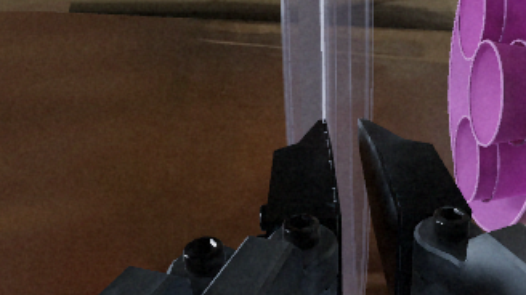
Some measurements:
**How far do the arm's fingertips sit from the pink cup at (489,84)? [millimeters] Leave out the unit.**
292

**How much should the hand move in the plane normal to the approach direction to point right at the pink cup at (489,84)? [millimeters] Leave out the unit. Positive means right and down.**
[141, 67]

